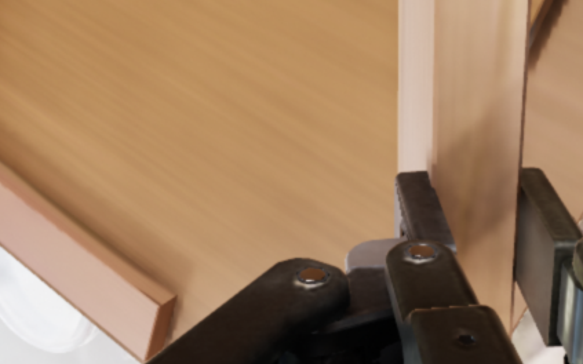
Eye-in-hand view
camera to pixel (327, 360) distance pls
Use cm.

11.9

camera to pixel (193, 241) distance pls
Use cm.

46.1

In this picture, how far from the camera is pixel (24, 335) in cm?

132.6

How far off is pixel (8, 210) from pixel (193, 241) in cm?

15.1

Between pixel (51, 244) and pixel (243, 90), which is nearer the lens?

pixel (243, 90)

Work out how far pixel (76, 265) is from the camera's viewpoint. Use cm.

50.4

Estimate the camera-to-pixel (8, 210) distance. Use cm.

52.7

